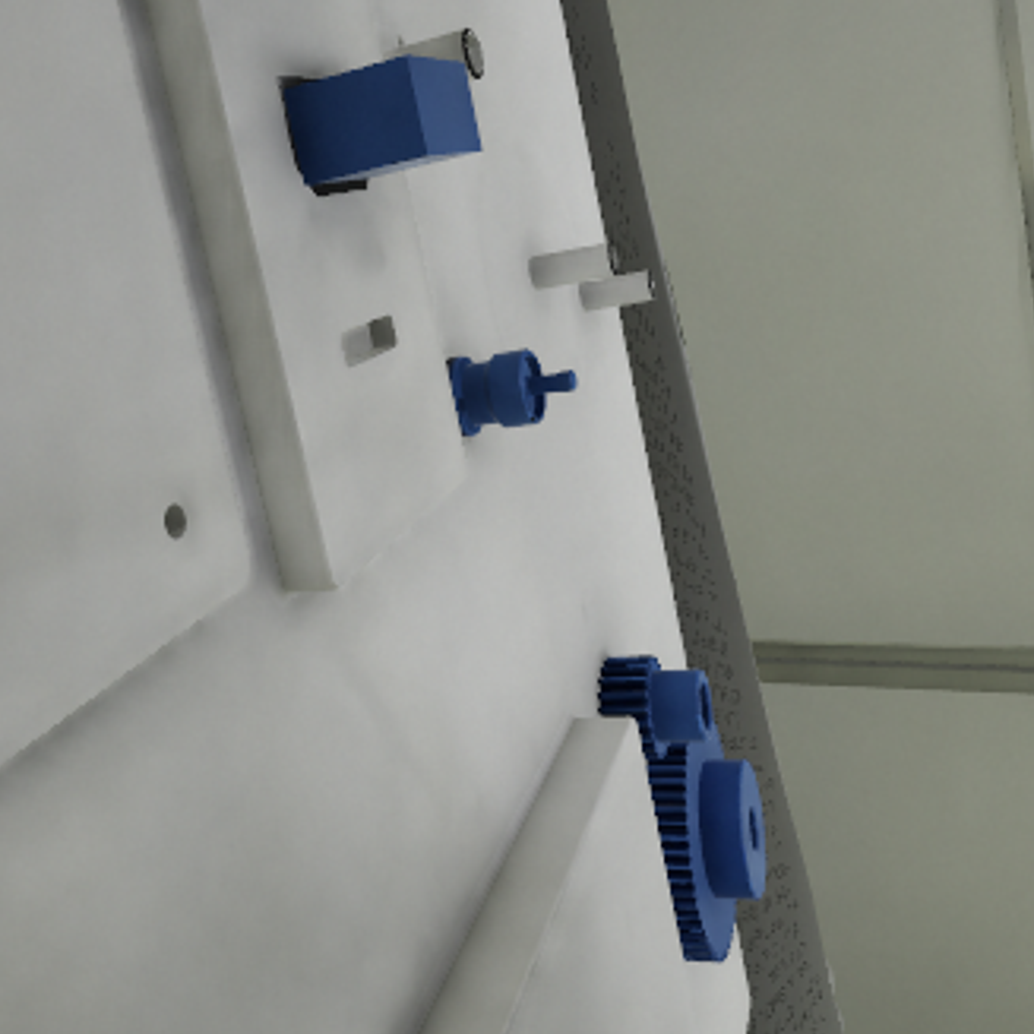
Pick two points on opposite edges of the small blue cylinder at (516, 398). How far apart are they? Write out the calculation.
Real span ~ 1.3 cm
Endpoints: (508, 351), (521, 426)
Apparent span = sqrt((521 - 508)**2 + (426 - 351)**2) = 76 px
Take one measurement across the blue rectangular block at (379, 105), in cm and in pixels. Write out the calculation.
Real span ~ 1.3 cm
Endpoints: (370, 63), (395, 170)
Apparent span = sqrt((395 - 370)**2 + (170 - 63)**2) = 110 px
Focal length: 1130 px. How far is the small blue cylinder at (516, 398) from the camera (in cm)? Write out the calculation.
Depth = focal length * real span / apparent span = 1130 * 1.3 / 76 = 19.3 cm
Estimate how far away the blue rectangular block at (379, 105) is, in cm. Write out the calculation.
Depth = focal length * real span / apparent span = 1130 * 1.3 / 110 = 13.4 cm
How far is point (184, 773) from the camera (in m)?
0.117
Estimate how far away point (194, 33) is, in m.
0.126
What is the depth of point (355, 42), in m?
0.162
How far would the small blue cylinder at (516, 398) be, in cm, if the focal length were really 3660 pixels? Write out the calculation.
Depth = focal length * real span / apparent span = 3660 * 1.3 / 76 = 62.6 cm
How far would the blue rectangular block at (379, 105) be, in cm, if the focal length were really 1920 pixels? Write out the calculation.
Depth = focal length * real span / apparent span = 1920 * 1.3 / 110 = 22.7 cm
